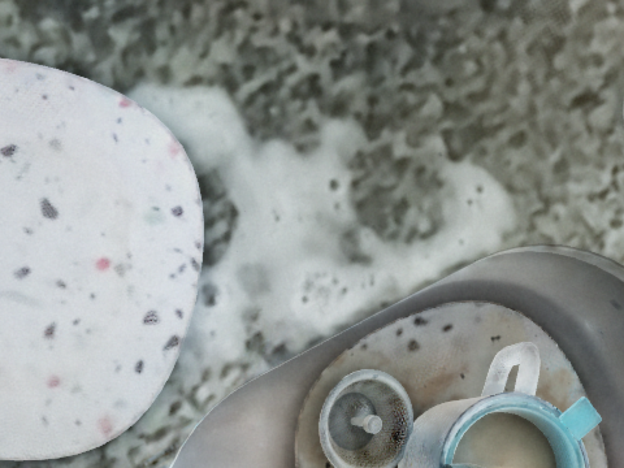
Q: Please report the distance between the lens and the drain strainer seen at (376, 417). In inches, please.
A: 31.7
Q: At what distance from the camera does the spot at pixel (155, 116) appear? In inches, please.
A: 26.4
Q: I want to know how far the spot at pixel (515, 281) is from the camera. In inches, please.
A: 32.8
